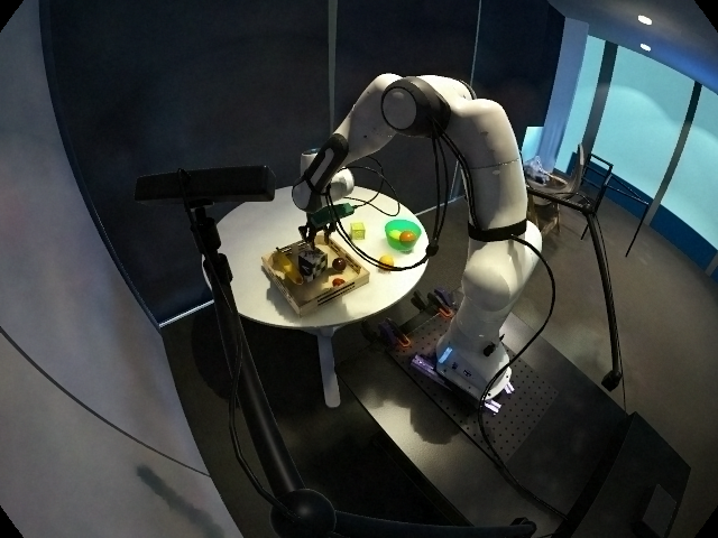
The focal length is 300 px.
The spot at x=332, y=191 or the green bowl at x=417, y=231: which one is nearer the camera?
a: the spot at x=332, y=191
b: the green bowl at x=417, y=231
Answer: a: the spot at x=332, y=191
what is distance of the spot at x=206, y=175 to the camera
a: 544 mm
b: 267 mm
Answer: b: 267 mm
Calculate the distance from the green bowl at x=417, y=231 to the spot at x=582, y=391.
a: 874 mm
b: 412 mm
Answer: a: 874 mm
does the camera sit more than 68 mm from the spot at x=247, y=470
a: Yes
b: No
Answer: a: Yes
Depth ordering question: the spot at x=415, y=501 in front of the spot at x=582, y=391 relative to the camera?
a: Yes
b: No
Answer: b: No
Order the spot at x=79, y=426 and the spot at x=370, y=65 by distance to the camera: which is closest?
a: the spot at x=79, y=426
b: the spot at x=370, y=65
Answer: a: the spot at x=79, y=426
